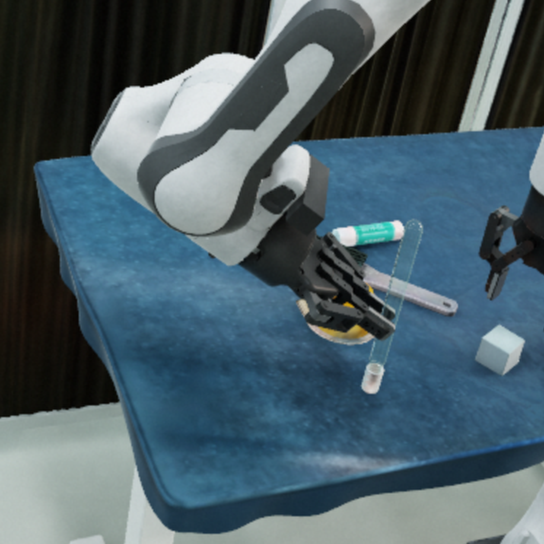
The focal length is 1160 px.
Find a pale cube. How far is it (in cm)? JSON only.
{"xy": [505, 349], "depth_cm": 129.4}
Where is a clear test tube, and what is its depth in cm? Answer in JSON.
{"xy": [407, 253], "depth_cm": 111.1}
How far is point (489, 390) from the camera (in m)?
1.29
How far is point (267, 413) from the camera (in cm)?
119.2
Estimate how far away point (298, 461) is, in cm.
114.6
